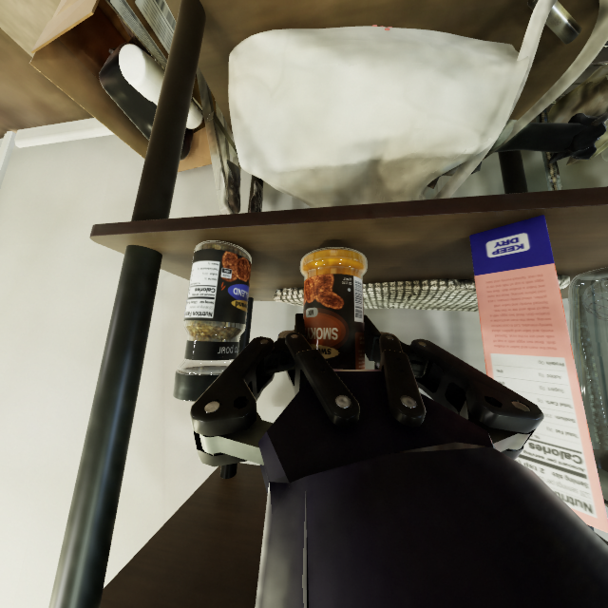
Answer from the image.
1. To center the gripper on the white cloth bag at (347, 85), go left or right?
The white cloth bag at (347, 85) lies to the gripper's right.
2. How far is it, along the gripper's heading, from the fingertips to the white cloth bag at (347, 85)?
Along the gripper's pointing direction, the white cloth bag at (347, 85) lies ahead of the fingertips by 0.175 meters.
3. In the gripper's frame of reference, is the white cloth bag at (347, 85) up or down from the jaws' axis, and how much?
The gripper's vertical error to the white cloth bag at (347, 85), expressed in its own frame, is 0.251 meters up.
